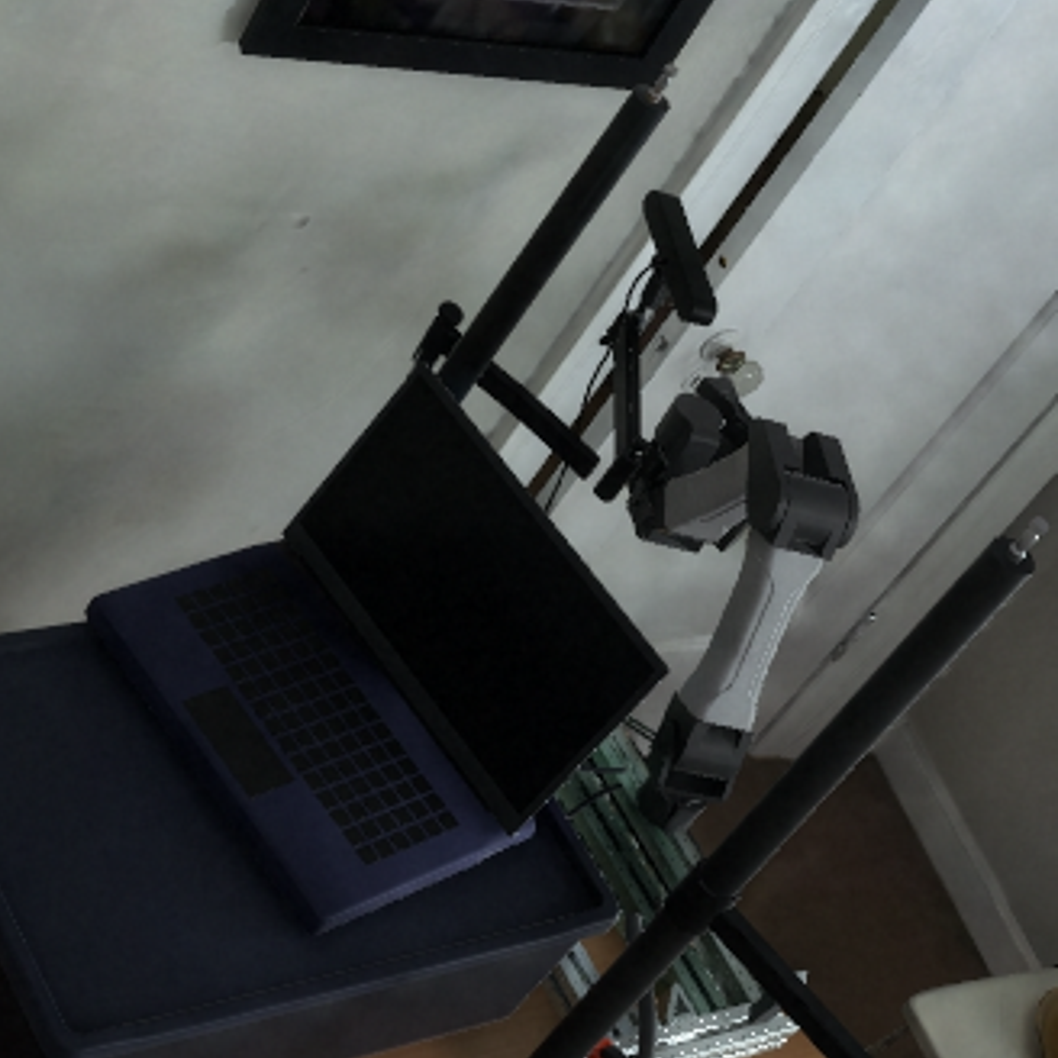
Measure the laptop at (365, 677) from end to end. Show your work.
Physical size ~ 37.0 cm
Edges: (209, 790), (563, 535)
Size in the image = sqrt((563 - 209)**2 + (790 - 535)**2) = 436 px
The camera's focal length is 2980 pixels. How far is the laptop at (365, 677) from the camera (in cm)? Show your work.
Distance from the camera = focal length * physical size / size in the image = 2980 * 37.0 / 436 = 252.9 cm
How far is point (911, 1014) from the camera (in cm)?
346.3
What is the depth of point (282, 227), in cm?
311.0
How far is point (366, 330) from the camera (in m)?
3.293
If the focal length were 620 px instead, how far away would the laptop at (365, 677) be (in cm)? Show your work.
Distance from the camera = focal length * physical size / size in the image = 620 * 37.0 / 436 = 52.6 cm
